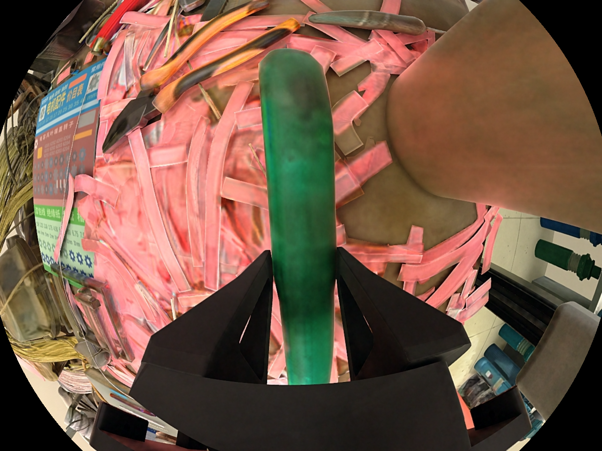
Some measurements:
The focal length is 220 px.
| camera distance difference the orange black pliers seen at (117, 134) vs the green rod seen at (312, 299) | 0.9 inches |
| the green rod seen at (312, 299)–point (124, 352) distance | 11.0 inches |
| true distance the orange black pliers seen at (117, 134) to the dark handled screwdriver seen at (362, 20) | 8.8 inches |
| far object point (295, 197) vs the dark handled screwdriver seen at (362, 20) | the dark handled screwdriver seen at (362, 20) |
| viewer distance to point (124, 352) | 7.1 inches |
